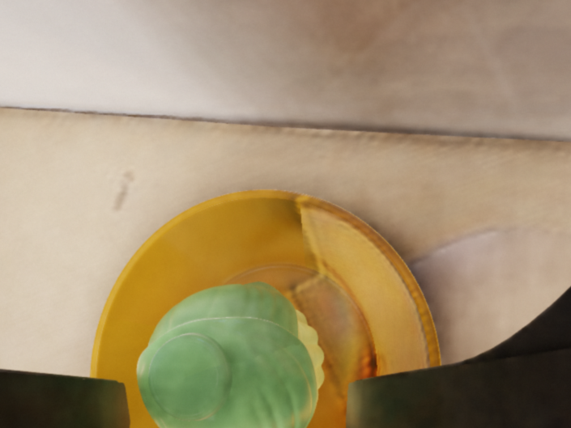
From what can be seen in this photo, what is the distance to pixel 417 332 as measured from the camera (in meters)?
0.107

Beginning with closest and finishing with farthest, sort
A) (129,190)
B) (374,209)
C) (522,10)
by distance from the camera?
(522,10) → (374,209) → (129,190)

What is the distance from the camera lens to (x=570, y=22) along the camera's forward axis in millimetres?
80

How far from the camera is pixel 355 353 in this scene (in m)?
0.130

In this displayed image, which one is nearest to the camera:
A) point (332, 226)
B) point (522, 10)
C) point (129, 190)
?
point (522, 10)

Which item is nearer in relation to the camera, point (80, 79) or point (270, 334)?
point (270, 334)

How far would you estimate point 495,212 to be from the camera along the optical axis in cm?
13.1

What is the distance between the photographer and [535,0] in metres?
0.076

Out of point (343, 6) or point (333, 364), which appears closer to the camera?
point (343, 6)

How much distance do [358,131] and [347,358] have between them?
6.1 centimetres

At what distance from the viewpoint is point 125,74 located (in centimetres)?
13.2

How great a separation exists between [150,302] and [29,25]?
0.068 m

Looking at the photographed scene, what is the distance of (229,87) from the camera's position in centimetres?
13.0

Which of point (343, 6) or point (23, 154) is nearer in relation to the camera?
point (343, 6)

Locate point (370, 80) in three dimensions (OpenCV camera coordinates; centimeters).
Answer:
(1.8, -2.9, 11.2)

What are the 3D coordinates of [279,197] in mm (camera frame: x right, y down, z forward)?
(-2, -4, 118)

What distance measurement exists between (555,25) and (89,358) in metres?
0.140

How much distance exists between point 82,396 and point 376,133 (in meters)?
0.098

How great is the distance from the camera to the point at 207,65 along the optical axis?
0.118 meters

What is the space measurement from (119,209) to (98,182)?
0.50 inches

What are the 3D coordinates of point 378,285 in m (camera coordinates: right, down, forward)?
(0.021, 0.016, 0.118)

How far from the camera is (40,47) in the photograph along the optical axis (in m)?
0.123

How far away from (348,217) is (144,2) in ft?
0.191
